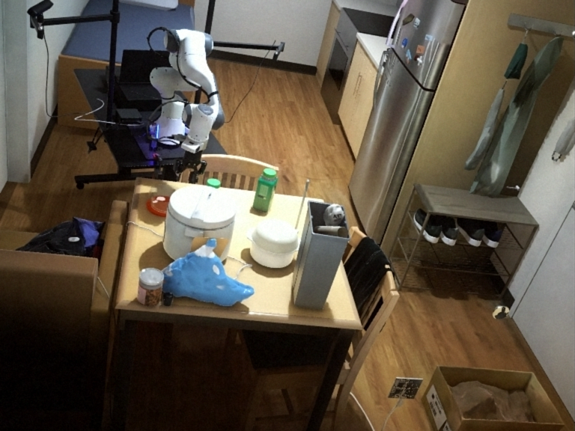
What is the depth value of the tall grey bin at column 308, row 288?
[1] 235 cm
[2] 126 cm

1

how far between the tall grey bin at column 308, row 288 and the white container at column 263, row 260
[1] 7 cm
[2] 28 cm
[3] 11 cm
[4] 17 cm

2

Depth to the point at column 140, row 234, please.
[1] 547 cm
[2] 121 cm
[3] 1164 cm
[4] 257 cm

4

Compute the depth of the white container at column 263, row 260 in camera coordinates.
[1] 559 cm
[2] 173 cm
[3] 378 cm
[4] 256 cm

4

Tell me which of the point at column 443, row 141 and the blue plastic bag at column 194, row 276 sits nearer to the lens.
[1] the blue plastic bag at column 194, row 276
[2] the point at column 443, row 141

1

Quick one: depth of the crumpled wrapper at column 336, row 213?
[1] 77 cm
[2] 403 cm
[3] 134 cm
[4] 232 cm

4

